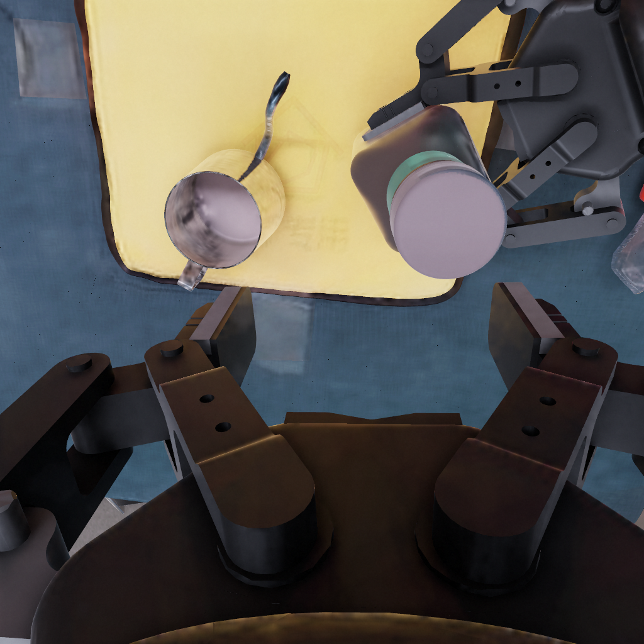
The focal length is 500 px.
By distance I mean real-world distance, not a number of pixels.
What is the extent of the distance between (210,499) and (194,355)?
5.0 centimetres

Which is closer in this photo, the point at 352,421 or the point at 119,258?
the point at 352,421

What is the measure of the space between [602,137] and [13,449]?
25.5 centimetres

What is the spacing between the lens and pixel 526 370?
0.289ft

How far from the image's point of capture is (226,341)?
126 mm

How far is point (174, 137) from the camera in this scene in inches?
14.72

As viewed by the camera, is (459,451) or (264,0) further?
(264,0)

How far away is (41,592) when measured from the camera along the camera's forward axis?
2.65 inches

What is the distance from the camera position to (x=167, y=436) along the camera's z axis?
11.3 centimetres

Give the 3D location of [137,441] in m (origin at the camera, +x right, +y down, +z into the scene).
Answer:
(-0.041, 0.026, 0.112)

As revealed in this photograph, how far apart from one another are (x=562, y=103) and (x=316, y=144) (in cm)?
18.2

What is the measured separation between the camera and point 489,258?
0.580 feet

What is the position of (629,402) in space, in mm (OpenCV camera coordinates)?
(60, 16, 98)

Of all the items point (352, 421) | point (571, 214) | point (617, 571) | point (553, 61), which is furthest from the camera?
point (571, 214)

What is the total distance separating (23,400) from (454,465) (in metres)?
0.08

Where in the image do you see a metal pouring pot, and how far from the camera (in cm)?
[227,234], 40.0 cm

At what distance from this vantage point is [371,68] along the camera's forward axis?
1.132 ft

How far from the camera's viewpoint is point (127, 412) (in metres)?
0.11
